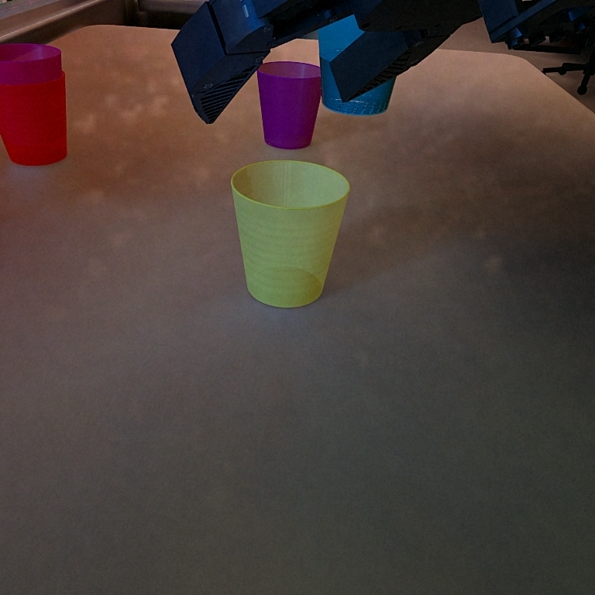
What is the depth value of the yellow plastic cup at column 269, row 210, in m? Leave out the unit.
0.34
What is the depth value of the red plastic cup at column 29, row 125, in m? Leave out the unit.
0.53
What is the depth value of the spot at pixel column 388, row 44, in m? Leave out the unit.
0.32
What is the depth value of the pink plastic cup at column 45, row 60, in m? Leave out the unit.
0.51
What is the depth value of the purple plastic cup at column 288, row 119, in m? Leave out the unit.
0.62
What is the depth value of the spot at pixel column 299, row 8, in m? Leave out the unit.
0.23
